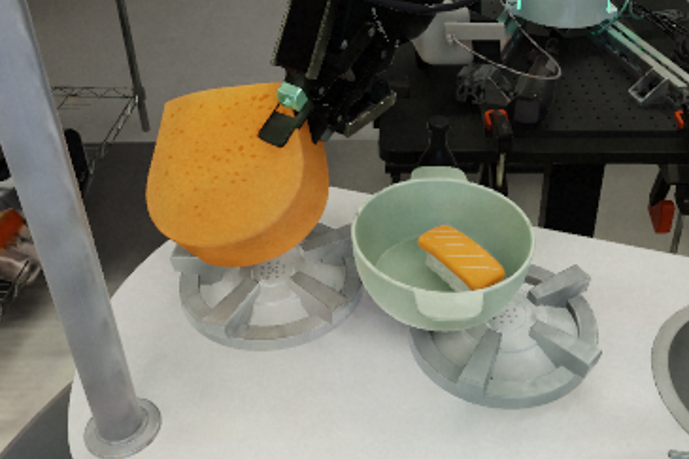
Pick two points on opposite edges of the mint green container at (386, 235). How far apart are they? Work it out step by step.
Physical span: about 12.0 cm
Edge pixels: (362, 205), (515, 295)
Span in pixels = sqrt((515 - 362)^2 + (295 - 205)^2) = 178 px
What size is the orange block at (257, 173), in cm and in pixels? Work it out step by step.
Physical span: about 11.8 cm
Edge pixels: (147, 186), (328, 166)
Span in pixels = sqrt((328 - 147)^2 + (186 - 166)^2) = 182 px
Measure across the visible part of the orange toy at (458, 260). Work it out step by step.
Physical span: about 3.3 cm
Edge pixels: (442, 279), (475, 242)
Span in pixels = sqrt((475 - 442)^2 + (279 - 242)^2) = 50 px
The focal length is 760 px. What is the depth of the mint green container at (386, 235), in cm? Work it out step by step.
Depth = focal length * physical span / span in pixels = 760 * 12.0 / 178 = 51.2 cm
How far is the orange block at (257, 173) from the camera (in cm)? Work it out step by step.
Depth = focal length * physical span / span in pixels = 760 * 11.8 / 182 = 49.3 cm
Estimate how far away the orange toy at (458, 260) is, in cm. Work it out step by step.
Depth = focal length * physical span / span in pixels = 760 * 3.3 / 50 = 50.2 cm
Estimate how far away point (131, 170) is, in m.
2.266
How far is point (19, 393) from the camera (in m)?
1.567
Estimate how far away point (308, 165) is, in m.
0.489
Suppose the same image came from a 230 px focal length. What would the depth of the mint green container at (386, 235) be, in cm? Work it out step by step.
Depth = focal length * physical span / span in pixels = 230 * 12.0 / 178 = 15.5 cm
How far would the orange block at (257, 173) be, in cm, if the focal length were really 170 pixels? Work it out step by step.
Depth = focal length * physical span / span in pixels = 170 * 11.8 / 182 = 11.0 cm
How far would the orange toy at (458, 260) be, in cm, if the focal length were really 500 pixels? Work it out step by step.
Depth = focal length * physical span / span in pixels = 500 * 3.3 / 50 = 33.0 cm
